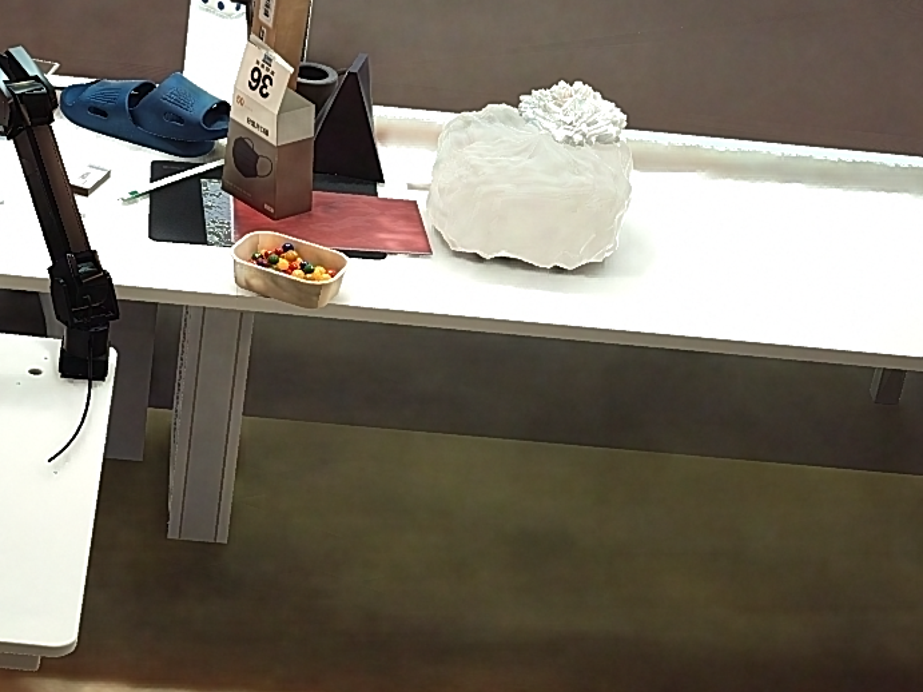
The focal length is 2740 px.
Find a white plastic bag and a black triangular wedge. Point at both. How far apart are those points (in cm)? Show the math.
White plastic bag: at (498, 198), depth: about 413.0 cm
Black triangular wedge: at (343, 138), depth: about 438.5 cm
Offset in the image plane: about 25.6 cm
Depth offset = 438.5 - 413.0 = 25.5 cm
Total distance = sqrt(offset in the image plane^2 + depth offset^2) = sqrt(25.6^2 + 25.5^2) = 36.1 cm
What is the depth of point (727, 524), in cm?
507.5
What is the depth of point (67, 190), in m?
3.742
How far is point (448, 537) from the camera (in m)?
4.935
